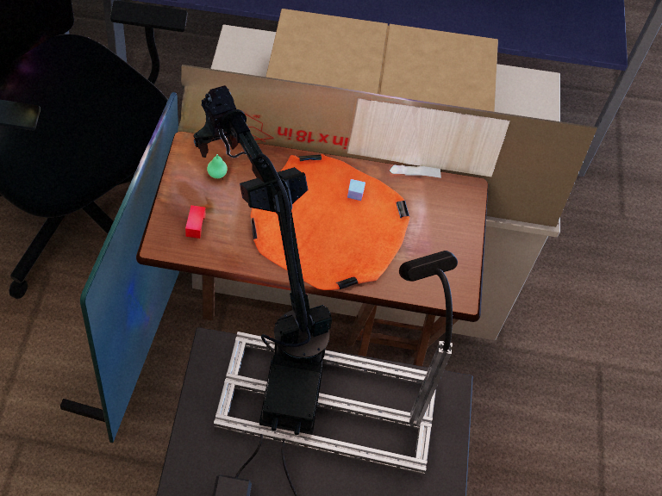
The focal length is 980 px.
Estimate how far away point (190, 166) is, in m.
2.040
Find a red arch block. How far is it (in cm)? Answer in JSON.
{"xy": [191, 227], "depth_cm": 191.8}
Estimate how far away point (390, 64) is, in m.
2.178
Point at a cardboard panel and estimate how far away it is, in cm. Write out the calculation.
Location: (523, 189)
Opposite edges: (181, 116), (576, 177)
Span in pixels = sqrt((576 - 181)^2 + (177 - 116)^2) = 400 px
True span: about 82.5 cm
Depth = focal length * true span / span in pixels = 980 * 82.5 / 400 = 202.1 cm
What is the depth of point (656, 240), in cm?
279.6
